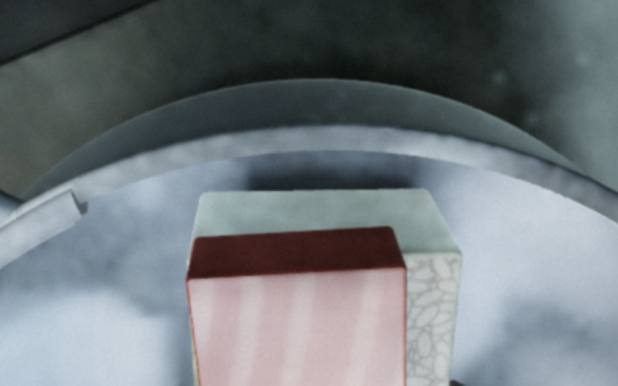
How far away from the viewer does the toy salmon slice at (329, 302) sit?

Close to 3.3 in.

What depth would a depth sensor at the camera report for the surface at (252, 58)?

I'd say 4.7 in.

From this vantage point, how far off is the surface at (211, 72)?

Around 4.7 in.

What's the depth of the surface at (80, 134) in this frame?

4.8 in, roughly.

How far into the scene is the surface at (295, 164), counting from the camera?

4.8 in, roughly.

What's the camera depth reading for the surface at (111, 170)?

2.7 in or so.

